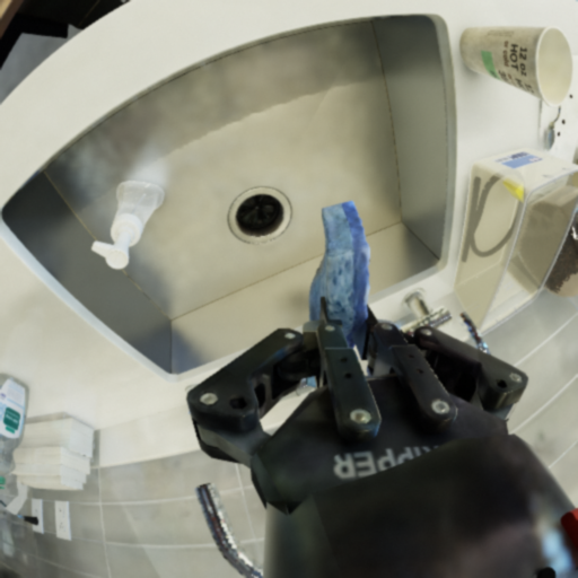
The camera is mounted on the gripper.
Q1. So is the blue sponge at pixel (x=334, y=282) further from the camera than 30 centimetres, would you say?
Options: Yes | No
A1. No

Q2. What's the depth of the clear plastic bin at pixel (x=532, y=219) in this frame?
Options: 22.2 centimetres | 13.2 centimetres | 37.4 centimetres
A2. 37.4 centimetres

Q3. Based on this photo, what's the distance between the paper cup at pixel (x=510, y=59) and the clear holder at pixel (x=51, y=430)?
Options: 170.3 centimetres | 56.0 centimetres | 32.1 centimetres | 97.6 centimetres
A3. 97.6 centimetres

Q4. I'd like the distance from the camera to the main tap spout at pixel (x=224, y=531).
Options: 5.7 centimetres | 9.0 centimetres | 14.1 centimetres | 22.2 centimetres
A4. 22.2 centimetres

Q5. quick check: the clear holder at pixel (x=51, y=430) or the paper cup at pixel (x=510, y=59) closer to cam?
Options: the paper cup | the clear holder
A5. the paper cup

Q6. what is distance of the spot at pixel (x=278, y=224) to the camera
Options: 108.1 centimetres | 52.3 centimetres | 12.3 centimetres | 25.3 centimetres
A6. 52.3 centimetres

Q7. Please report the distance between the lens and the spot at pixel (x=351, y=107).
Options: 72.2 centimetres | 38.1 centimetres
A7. 38.1 centimetres

